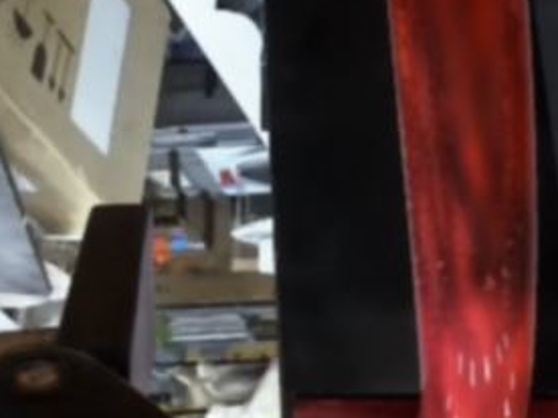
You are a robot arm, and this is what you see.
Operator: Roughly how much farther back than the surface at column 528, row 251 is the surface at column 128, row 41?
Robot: Around 1508 millimetres.
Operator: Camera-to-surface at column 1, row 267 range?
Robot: Around 1443 millimetres.
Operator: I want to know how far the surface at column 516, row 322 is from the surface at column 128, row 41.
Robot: Around 1550 millimetres.
